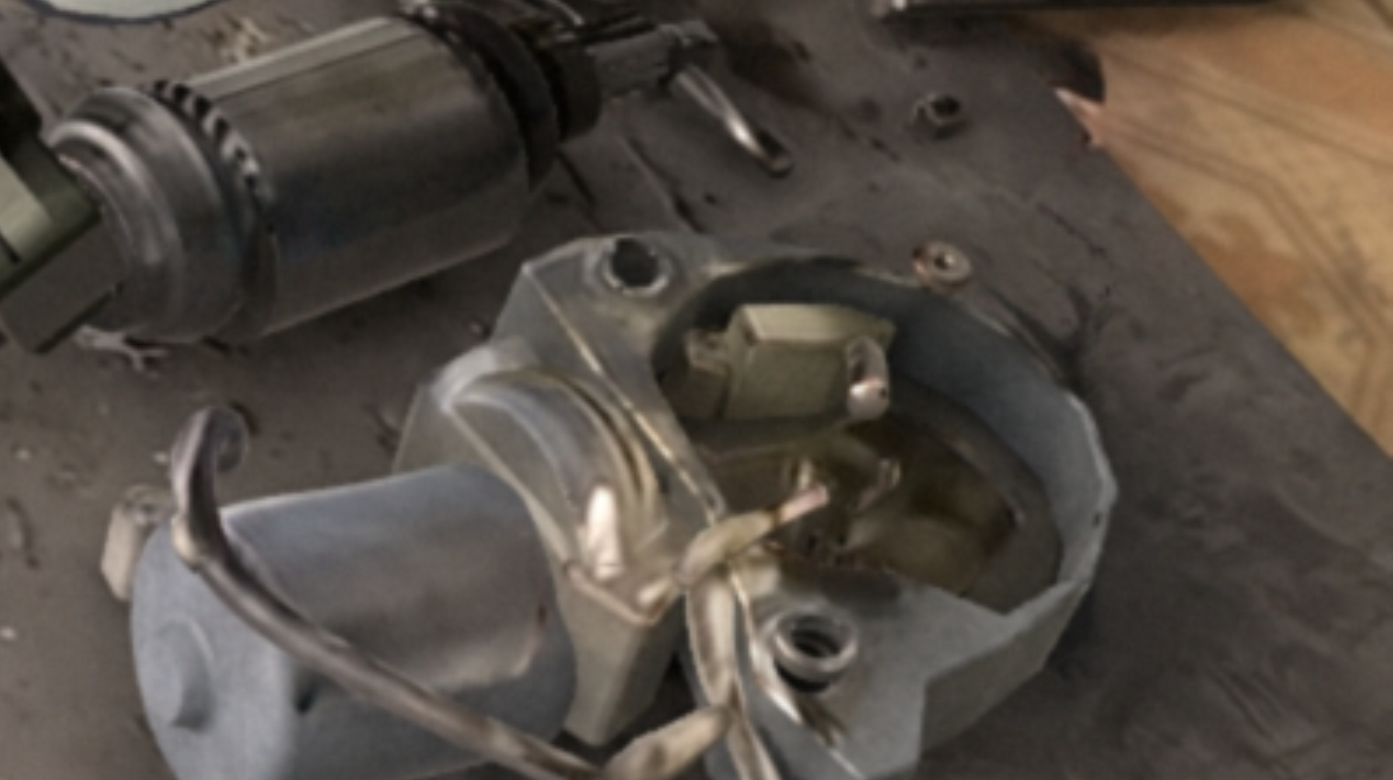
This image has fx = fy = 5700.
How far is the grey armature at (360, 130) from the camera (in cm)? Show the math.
Actual size ≈ 5.7 cm
Edge pixels: (333, 31), (402, 283)
Apparent size = sqrt((402 - 333)^2 + (283 - 31)^2) = 261 px
Depth = focal length * actual size / apparent size = 5700 * 5.7 / 261 = 124.5 cm
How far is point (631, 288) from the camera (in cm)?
111.9
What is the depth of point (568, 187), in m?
1.272
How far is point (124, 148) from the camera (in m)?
1.172
